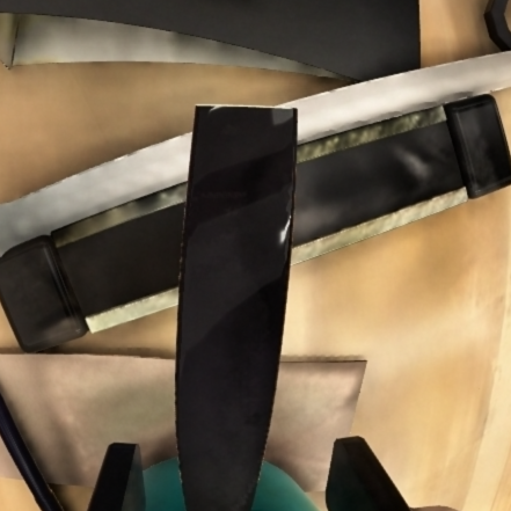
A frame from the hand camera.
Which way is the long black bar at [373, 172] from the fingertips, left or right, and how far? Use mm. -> 54 to the right
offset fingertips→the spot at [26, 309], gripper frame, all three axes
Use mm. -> 72 to the left / 25 up / 52 forward
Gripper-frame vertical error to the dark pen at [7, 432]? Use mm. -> 33 down
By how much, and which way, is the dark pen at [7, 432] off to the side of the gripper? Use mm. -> 92 to the left
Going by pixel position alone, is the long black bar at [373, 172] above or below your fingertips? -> above
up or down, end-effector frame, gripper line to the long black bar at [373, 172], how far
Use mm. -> 74 up
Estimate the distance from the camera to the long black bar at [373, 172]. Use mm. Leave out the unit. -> 140
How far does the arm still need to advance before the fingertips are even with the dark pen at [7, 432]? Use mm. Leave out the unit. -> 58
